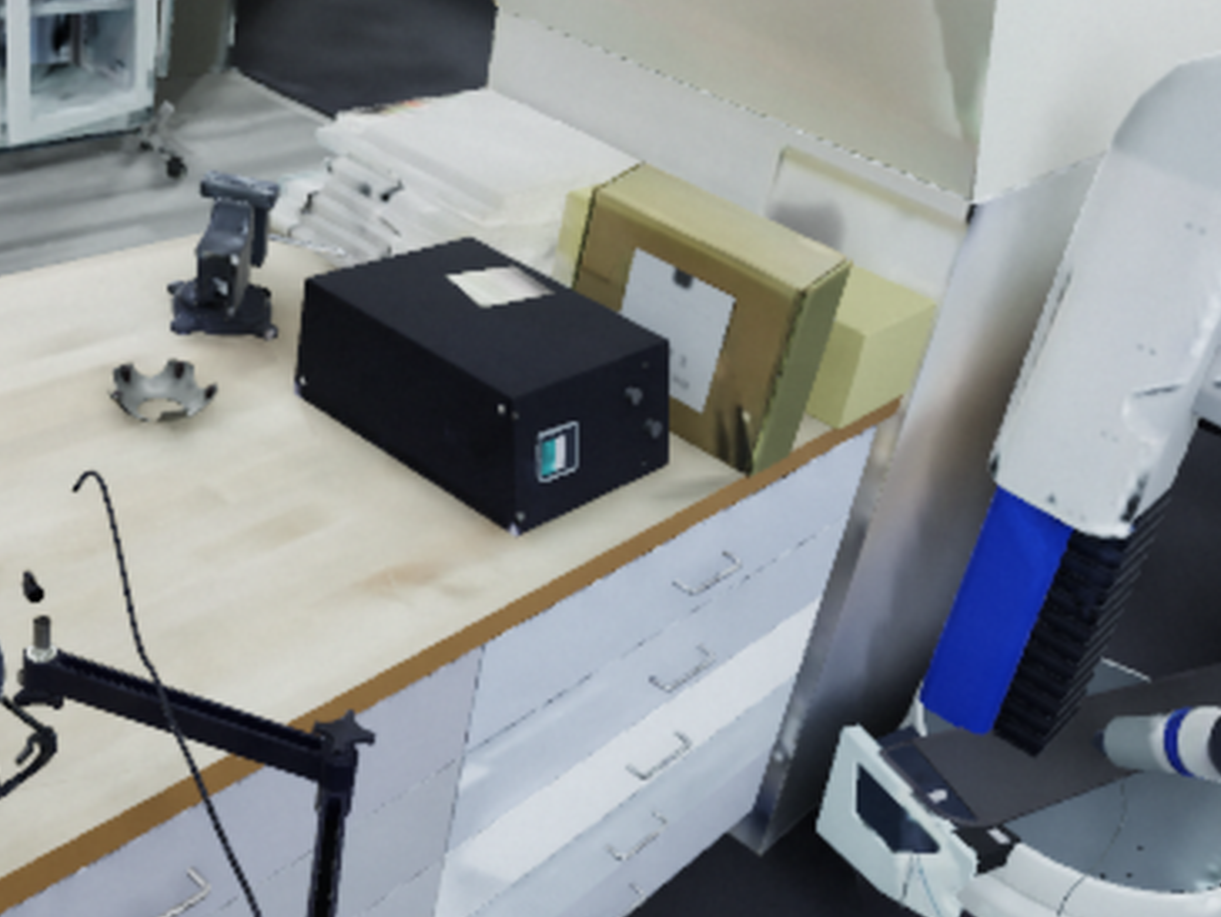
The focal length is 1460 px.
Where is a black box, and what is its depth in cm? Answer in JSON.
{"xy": [520, 409], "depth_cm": 144.1}
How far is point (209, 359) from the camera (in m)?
1.681
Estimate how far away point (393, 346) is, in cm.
151.8
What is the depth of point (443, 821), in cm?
150.2
